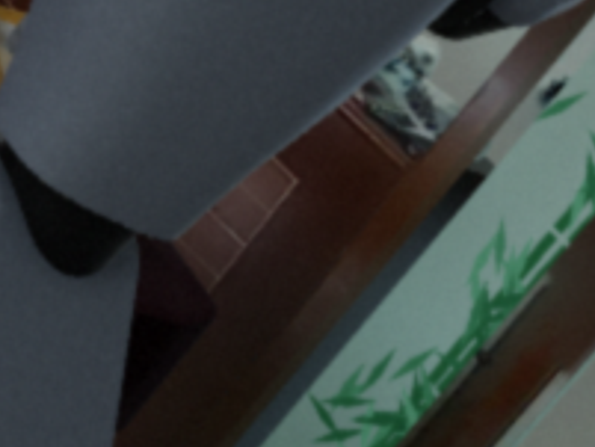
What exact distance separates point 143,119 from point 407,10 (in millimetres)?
211

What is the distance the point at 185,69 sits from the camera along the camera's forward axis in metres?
1.84

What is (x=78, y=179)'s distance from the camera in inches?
74.01

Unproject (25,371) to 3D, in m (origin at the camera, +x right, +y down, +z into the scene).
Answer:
(-0.200, 0.109, 1.899)

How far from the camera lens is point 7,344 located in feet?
6.20

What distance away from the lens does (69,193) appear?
6.188 feet

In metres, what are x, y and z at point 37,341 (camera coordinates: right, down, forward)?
(-0.193, 0.088, 1.912)

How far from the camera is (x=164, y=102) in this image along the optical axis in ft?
6.09

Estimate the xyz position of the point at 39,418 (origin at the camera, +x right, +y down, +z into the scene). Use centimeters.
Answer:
(-19.0, 14.5, 190.5)

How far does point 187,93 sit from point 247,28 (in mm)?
65

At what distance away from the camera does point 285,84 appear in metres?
1.89

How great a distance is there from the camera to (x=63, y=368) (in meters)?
1.93

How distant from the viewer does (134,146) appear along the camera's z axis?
6.147ft

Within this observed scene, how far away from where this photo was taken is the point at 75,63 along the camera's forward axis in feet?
6.07
